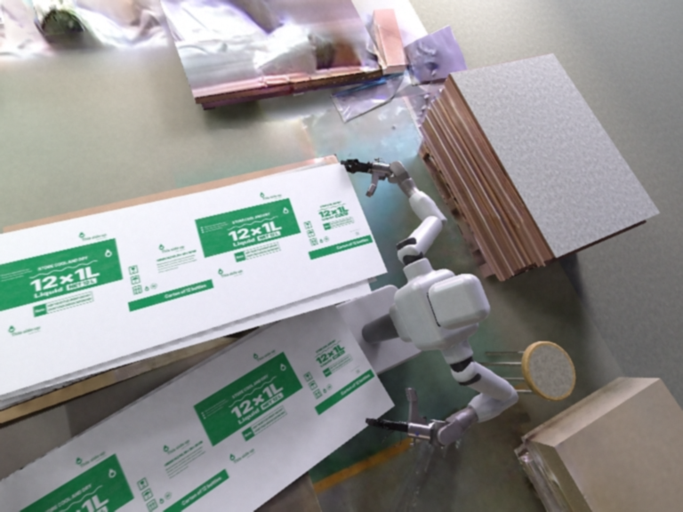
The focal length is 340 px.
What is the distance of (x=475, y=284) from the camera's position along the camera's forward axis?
0.996 m

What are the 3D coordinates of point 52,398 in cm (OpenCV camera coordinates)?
(-107.0, 52.9, 126.8)

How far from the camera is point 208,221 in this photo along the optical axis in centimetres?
139.0

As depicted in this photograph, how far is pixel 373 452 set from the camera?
2.139 m

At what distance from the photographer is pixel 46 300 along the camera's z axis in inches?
46.99

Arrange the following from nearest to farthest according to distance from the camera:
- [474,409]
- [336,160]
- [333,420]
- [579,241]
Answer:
1. [474,409]
2. [333,420]
3. [336,160]
4. [579,241]

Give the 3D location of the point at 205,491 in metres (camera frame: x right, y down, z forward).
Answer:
(-0.499, 0.865, 1.257)

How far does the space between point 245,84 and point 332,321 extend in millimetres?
2064

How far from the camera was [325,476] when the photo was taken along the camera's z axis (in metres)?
2.049

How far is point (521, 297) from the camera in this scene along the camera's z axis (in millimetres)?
2679

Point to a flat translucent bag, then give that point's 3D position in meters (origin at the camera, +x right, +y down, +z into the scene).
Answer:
[346, 108], at (0.042, -1.250, 2.905)

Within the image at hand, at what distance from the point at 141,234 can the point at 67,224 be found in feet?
0.867

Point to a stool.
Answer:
(554, 372)

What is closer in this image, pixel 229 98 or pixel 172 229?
pixel 172 229

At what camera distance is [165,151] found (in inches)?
98.34

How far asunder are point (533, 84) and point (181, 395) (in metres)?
2.879

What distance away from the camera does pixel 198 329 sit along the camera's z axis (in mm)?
1251

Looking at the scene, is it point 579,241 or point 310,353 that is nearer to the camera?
point 310,353

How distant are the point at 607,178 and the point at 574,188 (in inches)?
11.97

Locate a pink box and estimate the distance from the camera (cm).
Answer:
(392, 65), 306.0 cm
